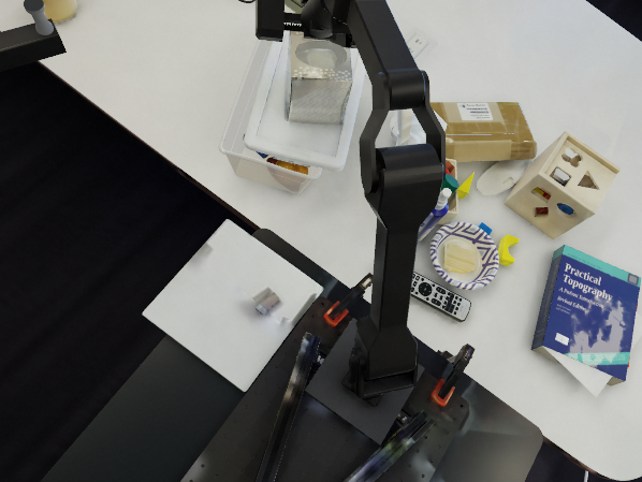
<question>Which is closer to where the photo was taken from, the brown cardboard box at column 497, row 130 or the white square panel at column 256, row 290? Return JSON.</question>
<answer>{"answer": "white square panel"}</answer>
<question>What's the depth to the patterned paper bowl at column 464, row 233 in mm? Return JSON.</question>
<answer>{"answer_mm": 1085}</answer>
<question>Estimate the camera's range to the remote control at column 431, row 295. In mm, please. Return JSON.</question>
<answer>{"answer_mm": 1016}</answer>
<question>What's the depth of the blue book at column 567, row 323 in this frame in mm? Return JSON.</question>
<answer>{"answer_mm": 1018}</answer>
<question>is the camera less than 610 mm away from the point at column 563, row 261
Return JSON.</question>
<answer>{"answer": false}</answer>
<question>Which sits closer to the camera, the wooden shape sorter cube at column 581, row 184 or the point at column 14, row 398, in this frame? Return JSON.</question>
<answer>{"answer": "wooden shape sorter cube at column 581, row 184"}</answer>
